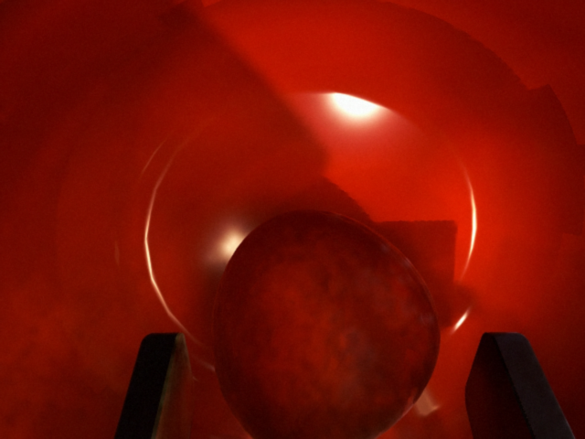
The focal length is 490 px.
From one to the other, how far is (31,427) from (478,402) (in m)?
0.08

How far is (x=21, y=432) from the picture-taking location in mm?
92

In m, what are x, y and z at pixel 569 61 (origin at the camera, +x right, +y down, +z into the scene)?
(0.046, -0.026, 0.082)

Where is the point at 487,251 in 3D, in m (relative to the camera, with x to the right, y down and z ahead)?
(0.047, 0.008, 0.119)

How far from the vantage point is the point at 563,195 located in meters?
0.10

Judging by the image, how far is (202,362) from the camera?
124 mm

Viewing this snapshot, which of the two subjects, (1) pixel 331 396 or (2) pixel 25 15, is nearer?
(2) pixel 25 15

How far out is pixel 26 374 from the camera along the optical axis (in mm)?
95

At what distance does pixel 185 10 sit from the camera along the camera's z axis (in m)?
0.08

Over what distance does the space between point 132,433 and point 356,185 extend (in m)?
0.07

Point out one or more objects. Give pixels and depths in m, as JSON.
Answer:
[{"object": "round red fruit", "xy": [293, 298], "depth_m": 0.079}]

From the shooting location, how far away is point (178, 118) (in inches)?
3.88

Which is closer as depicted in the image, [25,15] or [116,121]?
[25,15]

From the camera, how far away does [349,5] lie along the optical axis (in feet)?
0.28

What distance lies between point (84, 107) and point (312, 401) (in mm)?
61

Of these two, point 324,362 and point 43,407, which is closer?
point 324,362

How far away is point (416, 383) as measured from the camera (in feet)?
0.28

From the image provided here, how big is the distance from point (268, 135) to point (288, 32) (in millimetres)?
22
